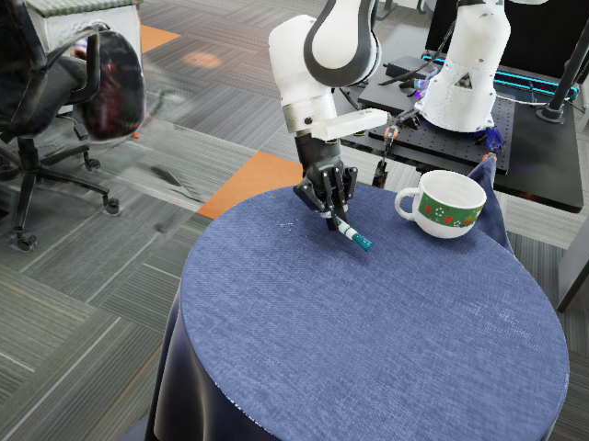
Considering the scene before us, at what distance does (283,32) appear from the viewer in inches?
31.80

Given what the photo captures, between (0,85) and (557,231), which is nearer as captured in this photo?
(0,85)

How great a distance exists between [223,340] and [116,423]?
2.747ft

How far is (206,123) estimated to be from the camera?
2739 mm

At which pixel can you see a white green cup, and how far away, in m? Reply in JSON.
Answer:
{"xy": [449, 198], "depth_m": 1.001}

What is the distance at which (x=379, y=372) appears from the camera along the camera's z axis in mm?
697

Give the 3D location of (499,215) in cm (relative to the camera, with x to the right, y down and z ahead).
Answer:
(40.5, -1.0, 102.2)

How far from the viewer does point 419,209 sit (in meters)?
0.932

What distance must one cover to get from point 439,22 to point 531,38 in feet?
0.833

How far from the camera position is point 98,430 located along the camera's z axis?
1323 millimetres

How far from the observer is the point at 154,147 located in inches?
97.53

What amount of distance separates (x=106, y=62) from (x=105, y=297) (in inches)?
44.91

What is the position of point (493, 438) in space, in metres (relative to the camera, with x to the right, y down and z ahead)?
(0.248, 0.273, 0.642)

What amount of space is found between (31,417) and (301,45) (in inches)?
46.87

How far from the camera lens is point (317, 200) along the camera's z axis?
2.818ft

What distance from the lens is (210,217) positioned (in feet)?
6.885

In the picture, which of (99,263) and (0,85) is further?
(99,263)

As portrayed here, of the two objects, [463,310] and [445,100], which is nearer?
[463,310]
